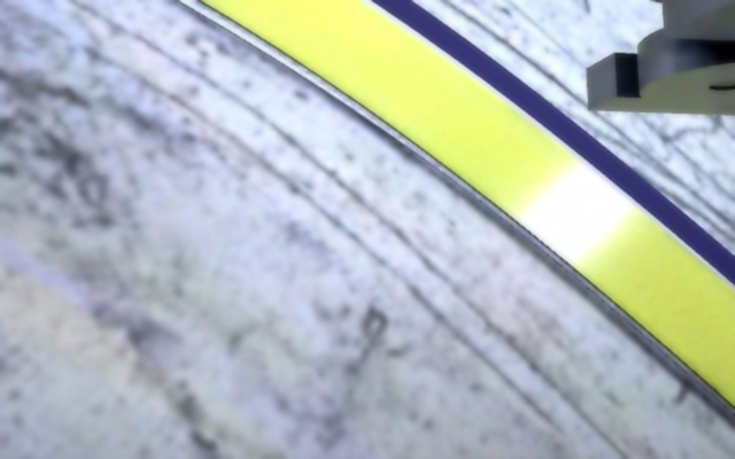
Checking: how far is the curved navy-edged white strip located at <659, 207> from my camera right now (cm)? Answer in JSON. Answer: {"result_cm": 27.0}
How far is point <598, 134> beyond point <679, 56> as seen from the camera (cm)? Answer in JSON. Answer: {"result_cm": 22.3}
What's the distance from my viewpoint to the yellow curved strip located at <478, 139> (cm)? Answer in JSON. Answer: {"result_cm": 25.7}
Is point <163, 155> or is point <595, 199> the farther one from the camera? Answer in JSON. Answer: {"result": "point <595, 199>"}
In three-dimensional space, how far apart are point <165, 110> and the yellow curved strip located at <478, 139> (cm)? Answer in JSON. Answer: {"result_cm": 9.1}
